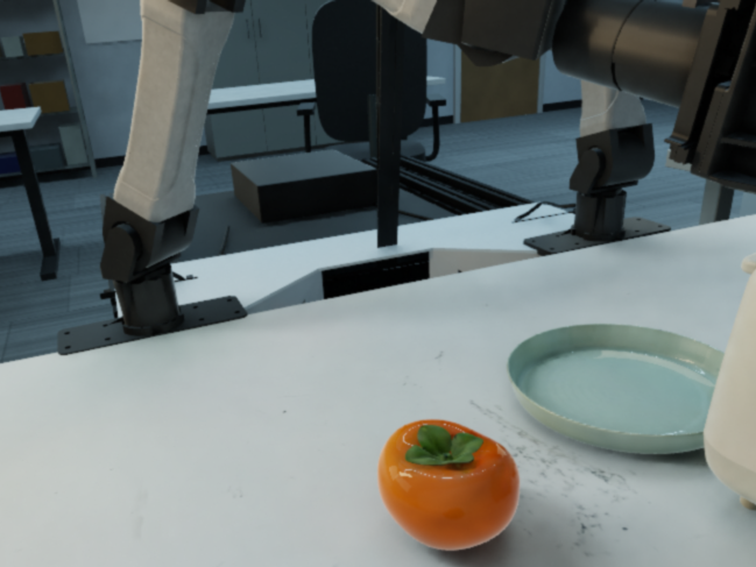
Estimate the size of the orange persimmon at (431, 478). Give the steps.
Actual size ≈ 8.3 cm
Endpoints: (381, 453), (512, 518)
Apparent size = √((512 − 381)² + (518 − 453)²) = 146 px
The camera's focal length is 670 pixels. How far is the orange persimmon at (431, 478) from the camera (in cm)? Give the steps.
Depth = focal length × actual size / apparent size = 670 × 8.3 / 146 = 38.1 cm
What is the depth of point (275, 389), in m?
0.589
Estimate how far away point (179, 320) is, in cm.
72.6
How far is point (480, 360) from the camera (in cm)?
61.2
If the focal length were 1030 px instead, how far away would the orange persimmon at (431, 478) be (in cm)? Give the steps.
Depth = focal length × actual size / apparent size = 1030 × 8.3 / 146 = 58.6 cm
